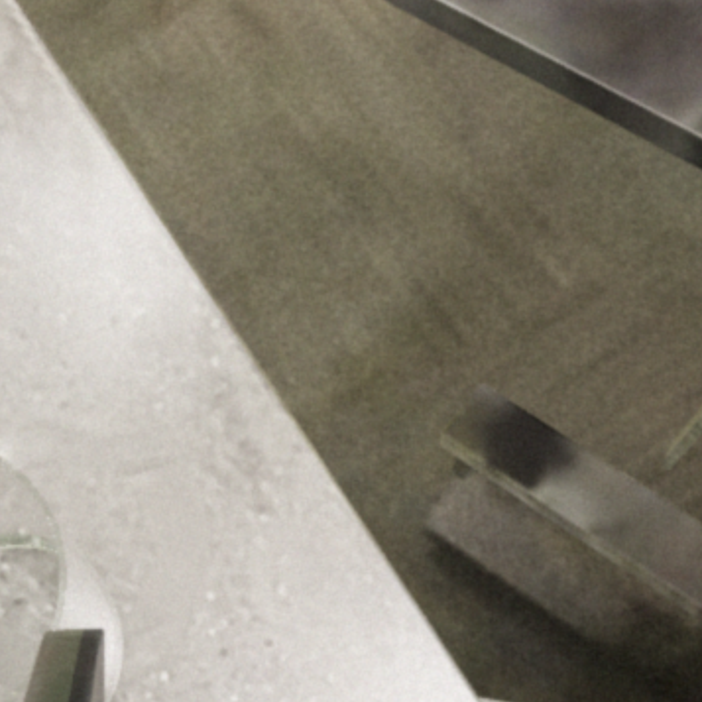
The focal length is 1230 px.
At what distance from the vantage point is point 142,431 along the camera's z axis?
41.3 centimetres

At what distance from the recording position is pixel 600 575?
1.373 meters

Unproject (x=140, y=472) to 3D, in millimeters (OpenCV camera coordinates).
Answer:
(-70, 41, 407)

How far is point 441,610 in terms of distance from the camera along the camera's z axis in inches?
53.58

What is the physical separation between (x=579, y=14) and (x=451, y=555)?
99.8 cm

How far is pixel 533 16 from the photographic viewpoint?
17.69 inches

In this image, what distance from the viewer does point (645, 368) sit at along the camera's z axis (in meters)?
1.469

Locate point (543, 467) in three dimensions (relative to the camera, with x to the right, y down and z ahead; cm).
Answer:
(16.2, 9.9, 108.2)

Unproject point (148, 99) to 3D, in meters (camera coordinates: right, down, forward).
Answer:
(-0.272, -0.338, 1.646)

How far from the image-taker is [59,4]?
67.59 inches

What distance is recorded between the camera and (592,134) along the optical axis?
1.598 m

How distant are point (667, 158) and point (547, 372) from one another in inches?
12.77

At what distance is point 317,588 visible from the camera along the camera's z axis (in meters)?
0.390

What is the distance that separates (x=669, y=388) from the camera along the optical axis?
1459mm

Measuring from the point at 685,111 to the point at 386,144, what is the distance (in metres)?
1.190
